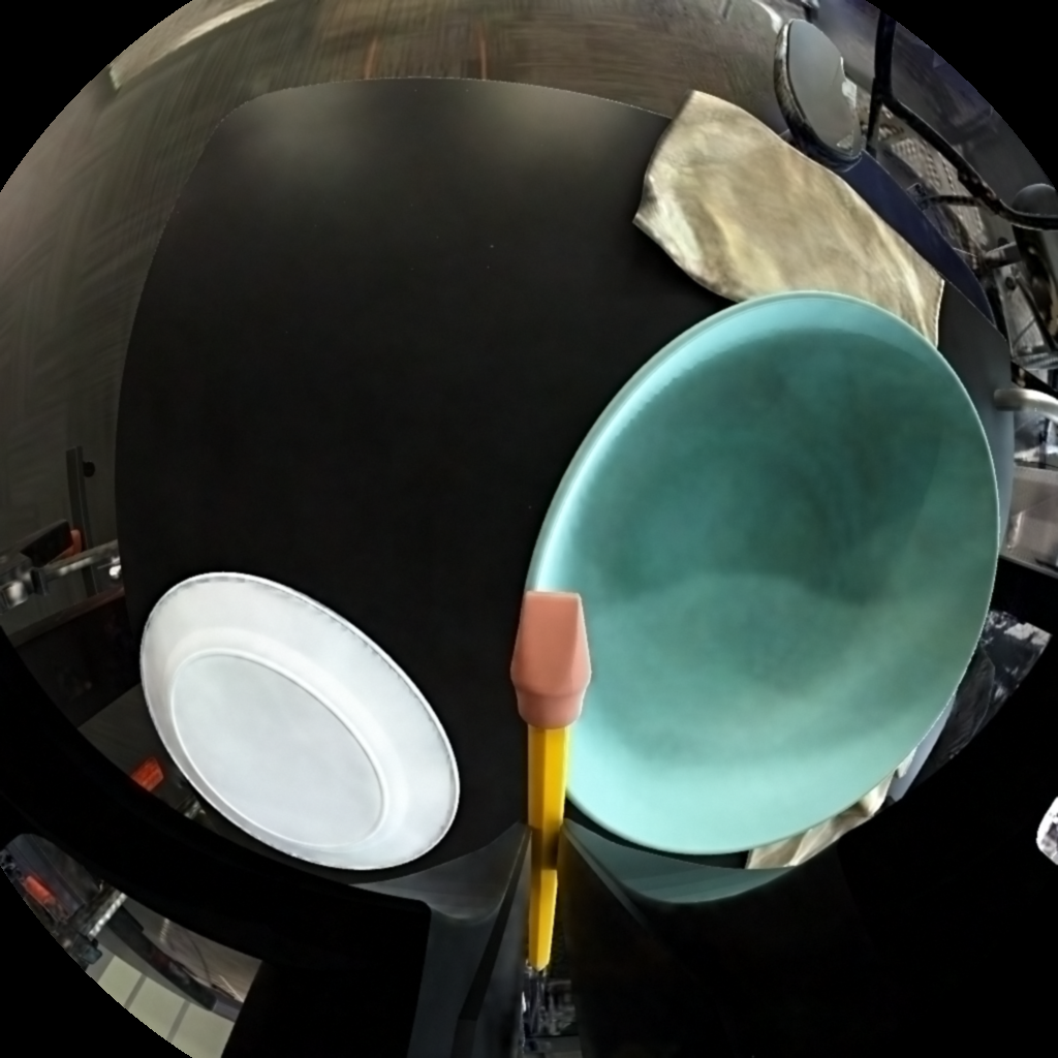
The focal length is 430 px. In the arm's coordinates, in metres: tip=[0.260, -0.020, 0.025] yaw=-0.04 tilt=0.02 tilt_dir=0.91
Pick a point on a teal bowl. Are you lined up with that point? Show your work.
Teal bowl: pixel (781, 633)
Going straight down, the gripper lands at: (534, 677)
Error right in the image ≈ 0.106 m
Error up in the image ≈ 0.015 m
Image right, in the arm's axes = (cos(yaw), sin(yaw)) = (cos(-0.04), sin(-0.04)) = (0.999, -0.040)
Image up, in the arm's axes = (-sin(yaw), cos(yaw)) = (0.040, 0.999)
Move = error right * image right + error up * image up = 0.106 * (0.999, -0.040) + 0.015 * (0.040, 0.999) = (0.106, 0.011) m
Goal = tip + move = (0.260, -0.020) + (0.106, 0.011) = (0.366, -0.009) m
Length of the move = sqrt(0.106^2 + 0.011^2) = 0.107 m
Lined up (within 0.02 m)? 0.107 >= 0.02, so no
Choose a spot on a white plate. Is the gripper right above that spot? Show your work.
White plate: pixel (278, 752)
Going straight down, the gripper lands at: (534, 677)
Error right in the image ≈ -0.120 m
Error up in the image ≈ -0.044 m
Image right, in the arm's axes = (cos(yaw), sin(yaw)) = (cos(-0.04), sin(-0.04)) = (0.999, -0.040)
Image up, in the arm's axes = (-sin(yaw), cos(yaw)) = (0.040, 0.999)
Move = error right * image right + error up * image up = -0.120 * (0.999, -0.040) + (-0.044) * (0.040, 0.999) = (-0.122, -0.039) m
Goal = tip + move = (0.260, -0.020) + (-0.122, -0.039) = (0.138, -0.059) m
Length of the move = sqrt((-0.122)^2 + (-0.039)^2) = 0.128 m
Lined up (within 0.02 m)? 0.128 >= 0.02, so no
